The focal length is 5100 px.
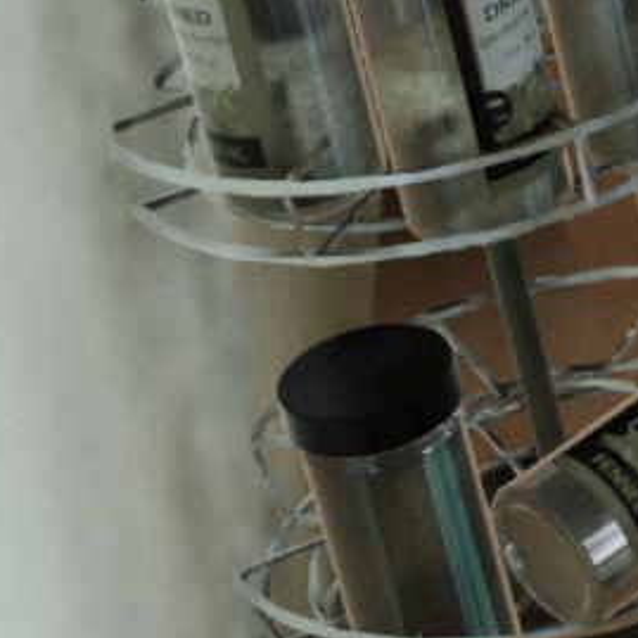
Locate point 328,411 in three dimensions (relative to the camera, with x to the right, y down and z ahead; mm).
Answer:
(2, 22, 1188)

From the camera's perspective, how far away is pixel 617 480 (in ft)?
3.918

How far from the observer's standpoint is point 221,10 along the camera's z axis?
45.38 inches

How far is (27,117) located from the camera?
110.5cm

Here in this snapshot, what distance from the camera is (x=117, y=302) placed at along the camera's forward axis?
1170 millimetres

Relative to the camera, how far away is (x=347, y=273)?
154.4 cm

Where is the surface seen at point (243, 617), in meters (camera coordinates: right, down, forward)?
(-0.019, 0.074, 1.261)

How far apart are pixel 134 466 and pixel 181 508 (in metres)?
0.051

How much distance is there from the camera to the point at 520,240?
4.884 ft

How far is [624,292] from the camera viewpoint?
1.439 metres

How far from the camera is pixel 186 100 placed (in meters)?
1.207

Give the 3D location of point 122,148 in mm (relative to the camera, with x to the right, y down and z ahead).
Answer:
(-46, -40, 1190)

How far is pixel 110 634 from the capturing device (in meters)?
1.097
